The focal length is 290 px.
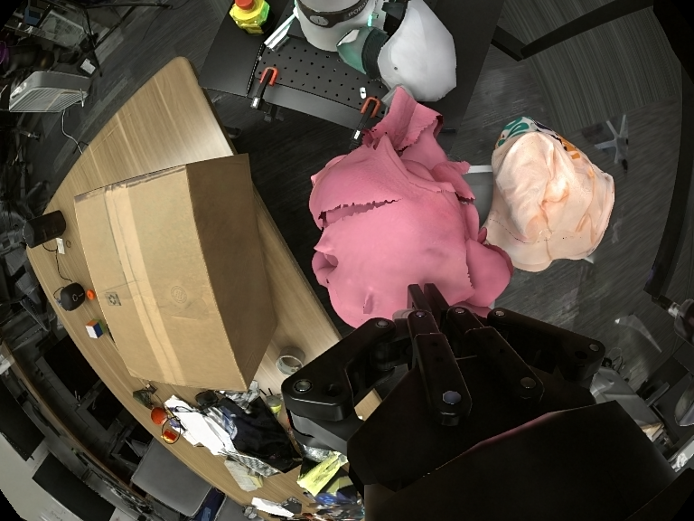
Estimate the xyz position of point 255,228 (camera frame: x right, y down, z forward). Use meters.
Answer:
(-0.221, -0.077, 0.662)

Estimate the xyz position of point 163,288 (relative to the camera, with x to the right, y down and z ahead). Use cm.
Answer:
(-34.3, 5.1, 45.7)

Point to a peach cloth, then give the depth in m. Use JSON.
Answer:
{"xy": [550, 176], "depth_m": 0.253}

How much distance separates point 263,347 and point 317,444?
0.62m

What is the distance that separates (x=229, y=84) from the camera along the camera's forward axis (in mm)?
521

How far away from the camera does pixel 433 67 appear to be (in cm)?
38.3

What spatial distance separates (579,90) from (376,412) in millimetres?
1991

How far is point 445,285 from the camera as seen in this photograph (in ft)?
0.57

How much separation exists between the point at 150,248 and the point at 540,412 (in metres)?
0.56

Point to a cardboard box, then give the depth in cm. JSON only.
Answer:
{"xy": [180, 299], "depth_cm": 46.5}

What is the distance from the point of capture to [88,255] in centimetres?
44.3

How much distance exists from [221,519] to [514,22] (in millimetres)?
3308

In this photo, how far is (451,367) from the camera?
8.2cm

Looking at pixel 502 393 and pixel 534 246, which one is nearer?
pixel 502 393

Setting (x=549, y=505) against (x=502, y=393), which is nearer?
(x=549, y=505)

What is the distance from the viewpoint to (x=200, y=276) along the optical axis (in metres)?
0.45

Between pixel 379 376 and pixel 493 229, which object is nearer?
pixel 379 376

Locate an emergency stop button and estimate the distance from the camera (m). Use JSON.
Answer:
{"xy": [251, 23], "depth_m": 0.423}

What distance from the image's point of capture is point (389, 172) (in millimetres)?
208

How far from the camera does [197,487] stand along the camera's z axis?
3.714 ft
